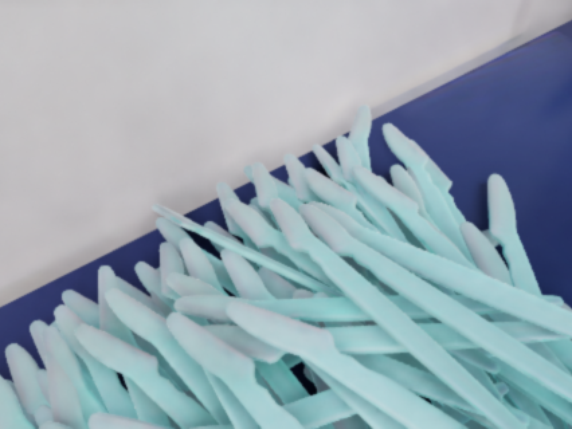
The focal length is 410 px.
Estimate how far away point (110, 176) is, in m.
0.251
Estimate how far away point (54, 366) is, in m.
0.188
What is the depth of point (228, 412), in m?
0.151
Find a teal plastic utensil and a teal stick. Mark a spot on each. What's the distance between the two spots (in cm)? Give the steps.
Teal plastic utensil: at (155, 386), depth ≈ 17.2 cm
Teal stick: at (355, 342), depth ≈ 15.1 cm
Offset in the image plane ≈ 8.2 cm
Depth offset = 17.2 - 15.1 = 2.1 cm
Distance = √(offset in the image plane² + depth offset²) = √(8.2² + 2.1²) = 8.5 cm
